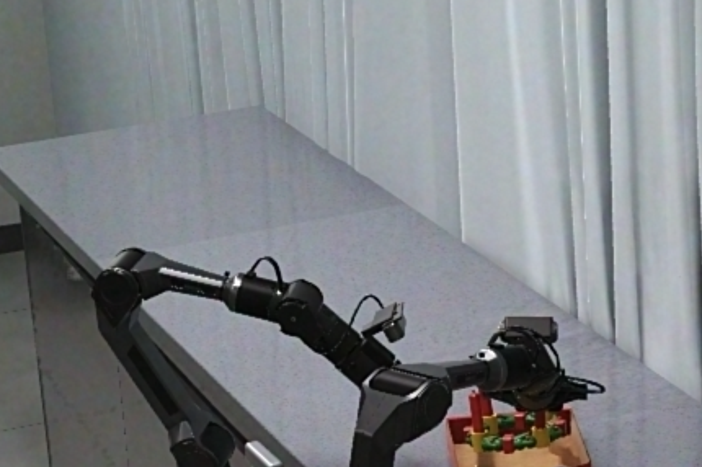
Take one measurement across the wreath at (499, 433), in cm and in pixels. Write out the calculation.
Actual size ≈ 14.7 cm
Endpoints: (463, 436), (566, 428)
Size in pixels = √((566 - 463)² + (436 - 428)²) = 103 px
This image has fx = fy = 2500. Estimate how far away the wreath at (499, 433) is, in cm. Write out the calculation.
Distance from the camera = focal length · actual size / size in pixels = 2500 · 14.7 / 103 = 356.8 cm
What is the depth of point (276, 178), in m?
4.927
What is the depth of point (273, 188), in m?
4.869
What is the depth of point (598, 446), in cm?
366.2
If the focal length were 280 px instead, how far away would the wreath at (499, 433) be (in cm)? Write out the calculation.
Distance from the camera = focal length · actual size / size in pixels = 280 · 14.7 / 103 = 40.0 cm
